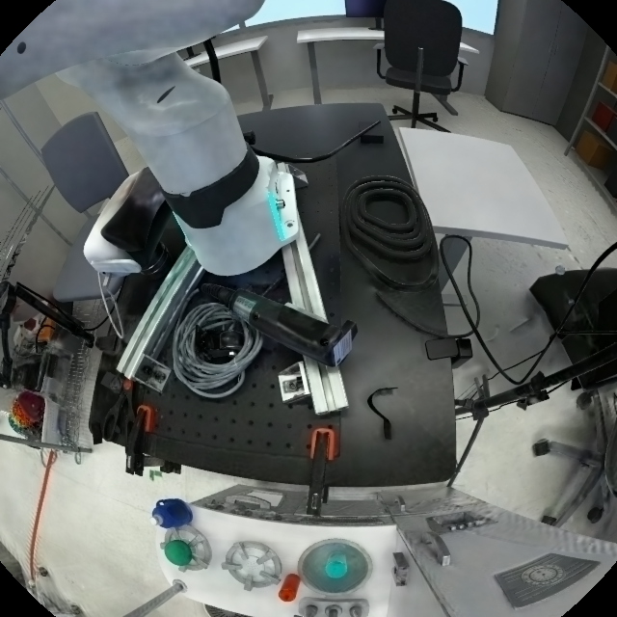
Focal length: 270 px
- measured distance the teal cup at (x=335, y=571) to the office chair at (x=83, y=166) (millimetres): 1603
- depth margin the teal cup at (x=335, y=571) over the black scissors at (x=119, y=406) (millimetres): 57
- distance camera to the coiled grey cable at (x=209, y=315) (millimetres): 382
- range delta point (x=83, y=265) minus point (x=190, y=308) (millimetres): 441
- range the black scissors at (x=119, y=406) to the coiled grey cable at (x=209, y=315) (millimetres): 227
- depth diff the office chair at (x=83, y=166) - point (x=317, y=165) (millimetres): 231
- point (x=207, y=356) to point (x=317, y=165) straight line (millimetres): 451
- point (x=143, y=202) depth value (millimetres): 326
